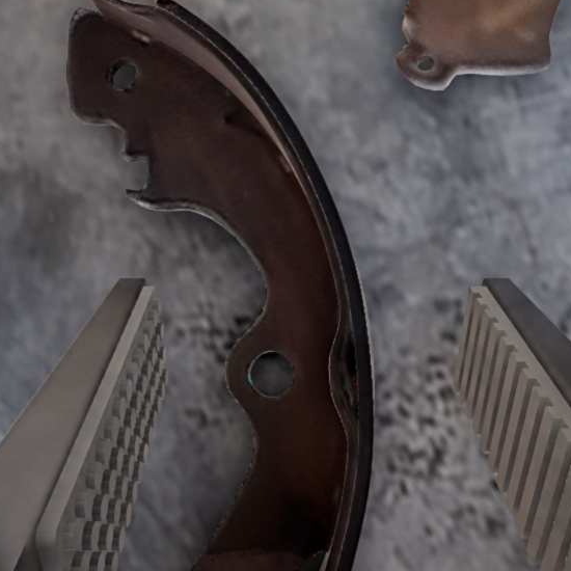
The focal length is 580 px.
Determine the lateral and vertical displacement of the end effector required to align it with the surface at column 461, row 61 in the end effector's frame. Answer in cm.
Right: 3.8 cm / up: 4.3 cm.

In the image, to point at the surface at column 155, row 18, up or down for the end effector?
Up.

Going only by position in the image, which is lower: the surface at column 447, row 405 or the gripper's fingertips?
The surface at column 447, row 405.

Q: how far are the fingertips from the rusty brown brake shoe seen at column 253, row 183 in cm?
4.7 cm.

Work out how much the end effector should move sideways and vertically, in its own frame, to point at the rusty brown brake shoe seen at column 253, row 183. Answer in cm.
Left: 1.2 cm / up: 1.6 cm.

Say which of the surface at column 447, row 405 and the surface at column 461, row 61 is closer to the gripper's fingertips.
The surface at column 447, row 405.

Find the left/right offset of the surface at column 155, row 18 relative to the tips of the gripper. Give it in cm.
Left: 3.5 cm.

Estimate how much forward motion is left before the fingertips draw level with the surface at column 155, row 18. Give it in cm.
5.4 cm.

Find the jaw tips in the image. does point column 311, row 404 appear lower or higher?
Lower.

